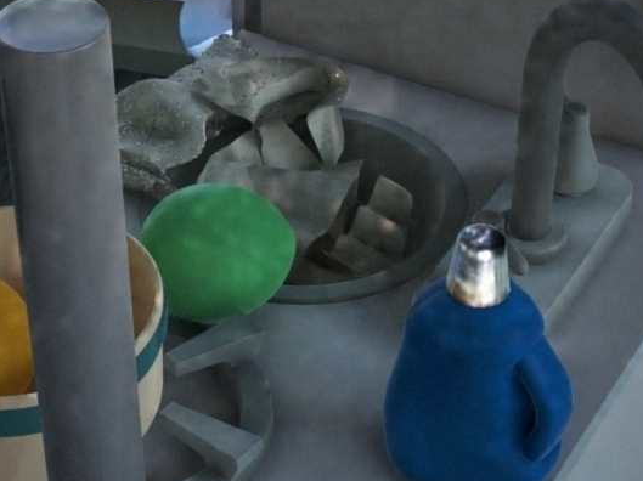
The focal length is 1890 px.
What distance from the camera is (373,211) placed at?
0.97m

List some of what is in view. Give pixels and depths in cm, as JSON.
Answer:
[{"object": "blue bottle", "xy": [471, 405], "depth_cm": 74.7}]

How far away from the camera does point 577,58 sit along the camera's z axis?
982mm

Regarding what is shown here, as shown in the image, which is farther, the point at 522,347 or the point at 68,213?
the point at 522,347

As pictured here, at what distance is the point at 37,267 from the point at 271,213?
0.42 m

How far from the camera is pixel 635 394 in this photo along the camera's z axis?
0.89 meters

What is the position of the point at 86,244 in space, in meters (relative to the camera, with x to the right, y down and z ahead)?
(-0.054, 0.001, 0.436)

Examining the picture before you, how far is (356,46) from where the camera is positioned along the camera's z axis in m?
1.05

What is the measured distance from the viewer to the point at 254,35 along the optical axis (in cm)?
108.2

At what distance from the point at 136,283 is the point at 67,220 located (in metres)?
0.37

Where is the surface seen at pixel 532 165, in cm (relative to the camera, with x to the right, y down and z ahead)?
(9.7, -3.4, 86.5)

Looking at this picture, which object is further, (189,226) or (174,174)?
(174,174)

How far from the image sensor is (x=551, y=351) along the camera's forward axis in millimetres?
745

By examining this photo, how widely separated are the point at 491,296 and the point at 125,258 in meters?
0.30

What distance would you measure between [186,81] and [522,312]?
34.1cm

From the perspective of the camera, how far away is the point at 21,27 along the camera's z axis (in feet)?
1.35

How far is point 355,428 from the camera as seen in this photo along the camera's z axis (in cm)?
82.7

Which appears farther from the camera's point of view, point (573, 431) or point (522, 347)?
point (573, 431)
